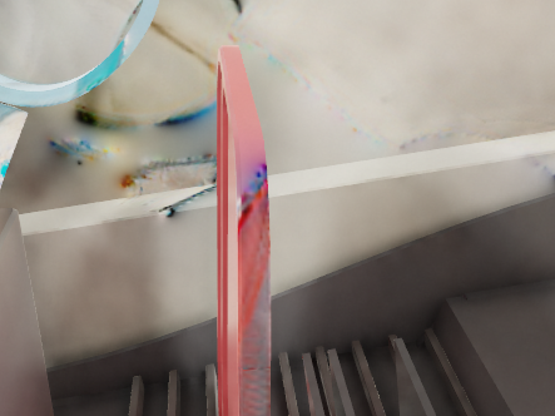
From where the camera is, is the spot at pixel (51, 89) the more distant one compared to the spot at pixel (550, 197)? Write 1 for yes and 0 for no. 0
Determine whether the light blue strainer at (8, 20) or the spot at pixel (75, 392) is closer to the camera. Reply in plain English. The light blue strainer at (8, 20) sits closer.
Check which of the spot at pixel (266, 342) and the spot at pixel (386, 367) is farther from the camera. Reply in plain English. The spot at pixel (386, 367), by depth.
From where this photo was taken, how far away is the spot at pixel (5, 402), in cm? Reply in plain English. Depth: 27.0 centimeters.
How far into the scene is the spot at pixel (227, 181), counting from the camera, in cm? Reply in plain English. The depth is 27.4 centimeters.
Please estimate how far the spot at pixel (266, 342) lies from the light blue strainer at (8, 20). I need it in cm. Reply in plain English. Just about 22.6 centimeters.
